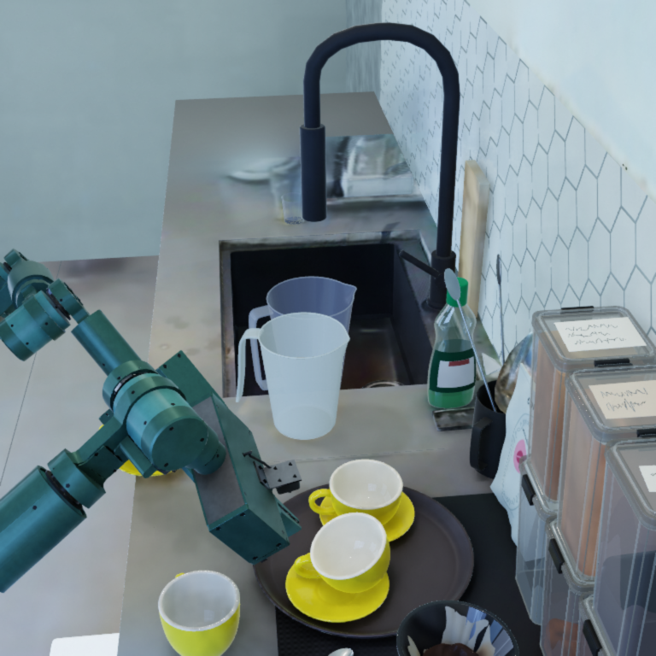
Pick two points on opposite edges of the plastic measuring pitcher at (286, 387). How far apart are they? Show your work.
Actual size ≈ 18.1 cm
Edges: (279, 431), (299, 312)
Size in pixels = √((299 - 279)² + (431 - 312)²) = 121 px
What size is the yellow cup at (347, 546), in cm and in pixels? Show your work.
Actual size ≈ 9.7 cm
Edges: (333, 586), (361, 512)
Size in pixels = √((361 - 333)² + (586 - 512)²) = 79 px
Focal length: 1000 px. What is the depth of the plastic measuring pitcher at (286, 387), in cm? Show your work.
Distance from the camera = focal length × actual size / size in pixels = 1000 × 18.1 / 121 = 149.6 cm
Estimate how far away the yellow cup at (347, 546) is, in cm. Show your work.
Distance from the camera = focal length × actual size / size in pixels = 1000 × 9.7 / 79 = 122.8 cm
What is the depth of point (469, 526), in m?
1.329
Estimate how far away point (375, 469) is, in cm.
133.6
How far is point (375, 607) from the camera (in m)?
1.176
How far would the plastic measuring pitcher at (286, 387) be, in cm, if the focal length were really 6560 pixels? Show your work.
Distance from the camera = focal length × actual size / size in pixels = 6560 × 18.1 / 121 = 981.3 cm
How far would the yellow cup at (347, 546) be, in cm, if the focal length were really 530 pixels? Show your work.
Distance from the camera = focal length × actual size / size in pixels = 530 × 9.7 / 79 = 65.1 cm
